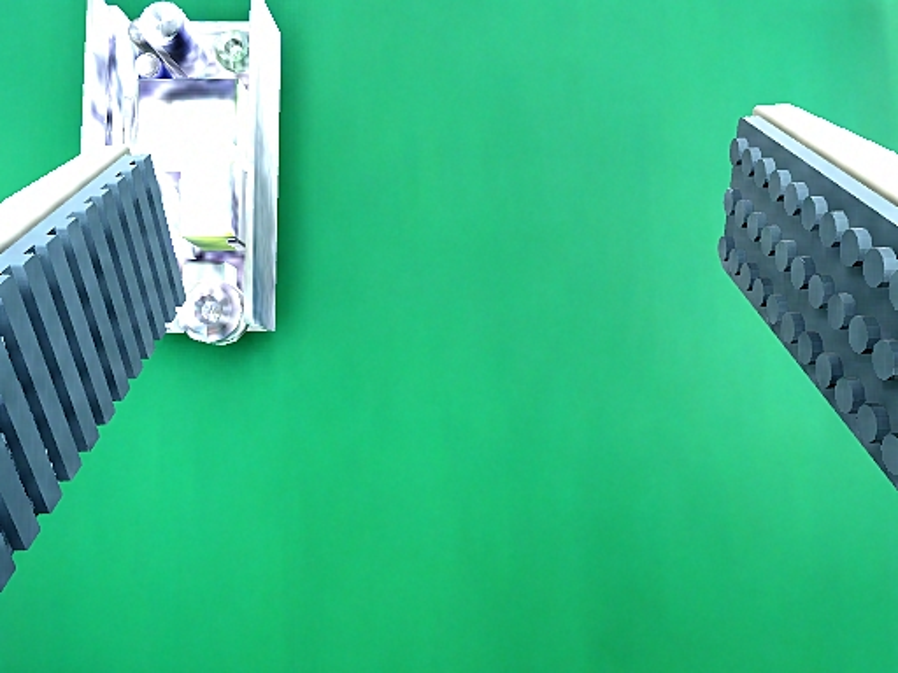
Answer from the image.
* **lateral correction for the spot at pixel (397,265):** Left
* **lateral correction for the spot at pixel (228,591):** Left
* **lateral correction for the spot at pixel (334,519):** Left
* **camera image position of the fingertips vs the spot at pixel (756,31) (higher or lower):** Lower
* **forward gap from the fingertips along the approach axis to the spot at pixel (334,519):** 87 mm
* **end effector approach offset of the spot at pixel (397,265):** 132 mm
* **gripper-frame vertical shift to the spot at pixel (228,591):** Down: 157 mm
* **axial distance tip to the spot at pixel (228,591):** 76 mm
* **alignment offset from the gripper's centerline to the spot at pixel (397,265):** Left: 14 mm, down: 70 mm
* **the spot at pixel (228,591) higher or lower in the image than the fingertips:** Lower
